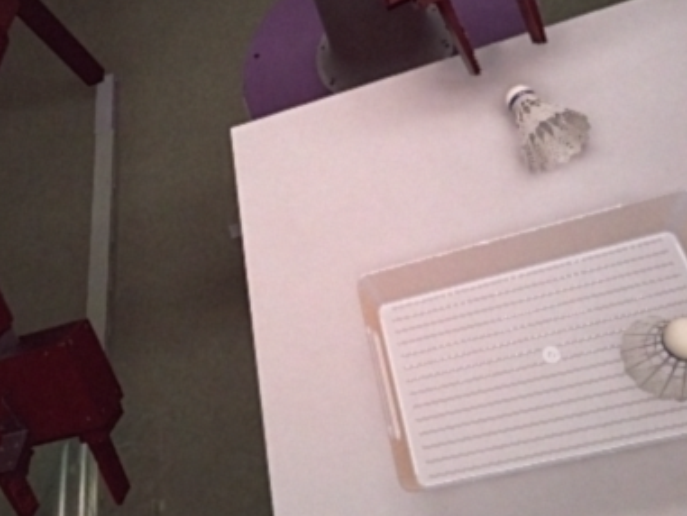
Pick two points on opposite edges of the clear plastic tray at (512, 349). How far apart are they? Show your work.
True span ≈ 16.7 cm
Edge pixels: (547, 223), (596, 456)
Apparent span = √((596 − 547)² + (456 − 223)²) = 238 px
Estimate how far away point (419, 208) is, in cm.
56.2
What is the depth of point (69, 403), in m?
0.52
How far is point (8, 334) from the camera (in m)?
0.53
